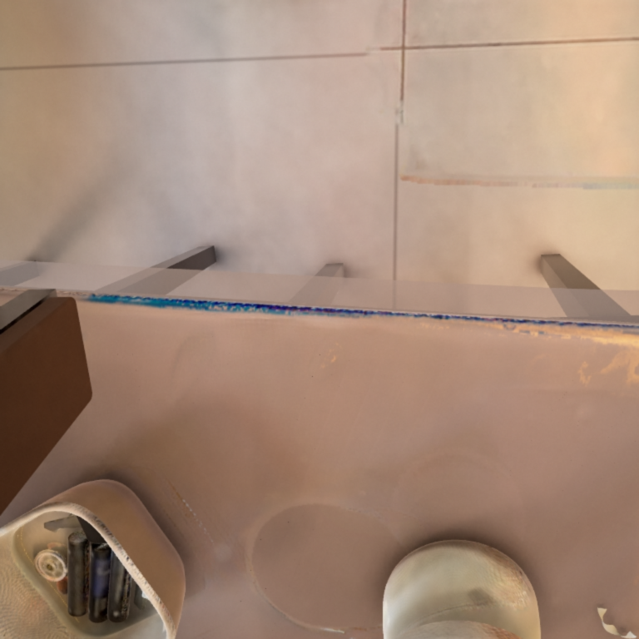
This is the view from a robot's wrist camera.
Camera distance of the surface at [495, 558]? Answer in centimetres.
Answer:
about 27.2 cm
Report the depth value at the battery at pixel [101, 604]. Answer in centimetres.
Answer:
about 31.6 cm
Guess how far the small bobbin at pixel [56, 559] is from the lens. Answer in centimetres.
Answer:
about 31.5 cm
